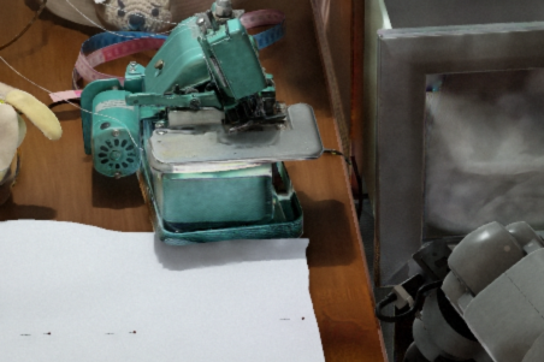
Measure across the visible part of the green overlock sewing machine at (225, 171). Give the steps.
Physical size ≈ 23.4 cm
Endpoints: (151, 60), (270, 239)
Apparent size = √((270 − 151)² + (239 − 60)²) = 215 px
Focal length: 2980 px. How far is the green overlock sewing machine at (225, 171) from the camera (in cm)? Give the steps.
Distance = focal length × physical size / apparent size = 2980 × 23.4 / 215 = 324.3 cm
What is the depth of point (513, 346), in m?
2.384
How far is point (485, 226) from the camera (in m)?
2.586
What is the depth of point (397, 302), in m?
2.614
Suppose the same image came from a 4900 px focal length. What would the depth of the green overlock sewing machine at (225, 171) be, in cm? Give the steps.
Distance = focal length × physical size / apparent size = 4900 × 23.4 / 215 = 533.3 cm
